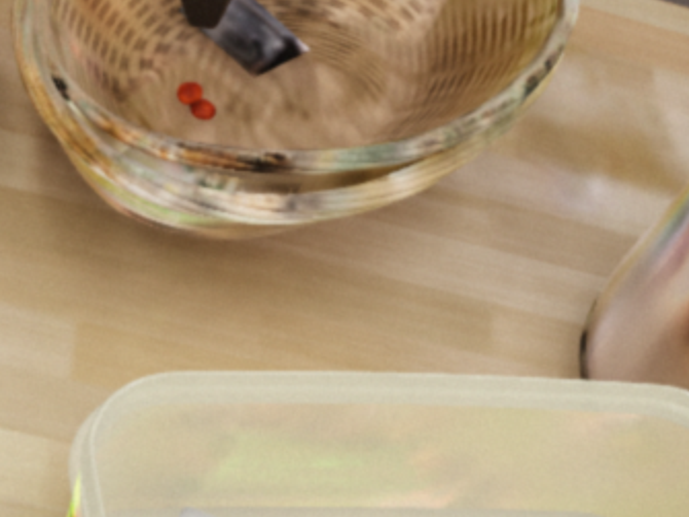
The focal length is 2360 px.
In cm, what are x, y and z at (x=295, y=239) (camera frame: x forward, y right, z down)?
(85.2, -1.8, -0.7)

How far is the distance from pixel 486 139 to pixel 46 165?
0.515 feet

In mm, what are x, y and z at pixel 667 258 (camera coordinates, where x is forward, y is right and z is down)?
(809, 111, 0)

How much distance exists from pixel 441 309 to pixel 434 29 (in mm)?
109

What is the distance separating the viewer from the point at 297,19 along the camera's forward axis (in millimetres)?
874

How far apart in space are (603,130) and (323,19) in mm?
138

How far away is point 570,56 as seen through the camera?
3.200ft

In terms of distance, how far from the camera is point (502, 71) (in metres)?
0.842

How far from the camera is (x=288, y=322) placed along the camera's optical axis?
2.704 feet

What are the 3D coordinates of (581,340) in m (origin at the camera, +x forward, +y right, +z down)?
(0.861, 0.086, 0.030)

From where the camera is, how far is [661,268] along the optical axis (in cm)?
81.2

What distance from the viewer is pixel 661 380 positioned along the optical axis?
0.805m

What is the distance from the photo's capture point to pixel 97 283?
0.807 meters

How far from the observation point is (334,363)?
819 millimetres

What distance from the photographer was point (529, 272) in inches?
34.71
